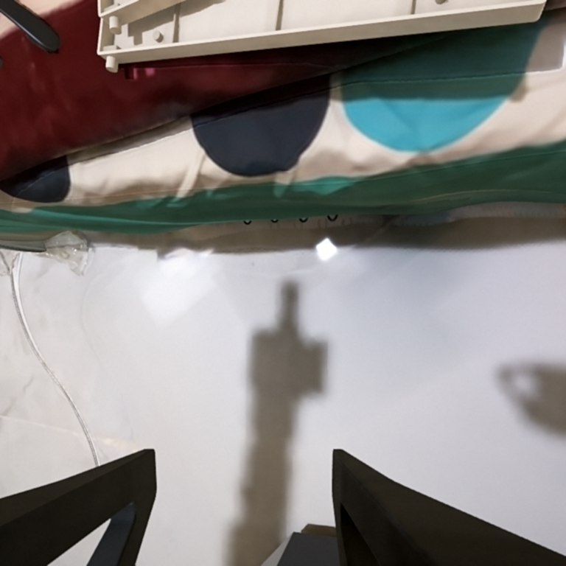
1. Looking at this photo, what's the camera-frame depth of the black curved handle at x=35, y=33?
9.9 inches
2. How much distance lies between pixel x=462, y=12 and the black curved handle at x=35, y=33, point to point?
10.6 inches
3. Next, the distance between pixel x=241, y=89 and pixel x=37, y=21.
6.1 inches
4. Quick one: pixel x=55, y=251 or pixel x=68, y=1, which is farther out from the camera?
pixel x=55, y=251
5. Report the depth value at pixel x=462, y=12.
6.2 inches
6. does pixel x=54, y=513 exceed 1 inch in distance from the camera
yes
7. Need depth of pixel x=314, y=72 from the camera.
8.5 inches
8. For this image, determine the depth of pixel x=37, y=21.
9.9 inches
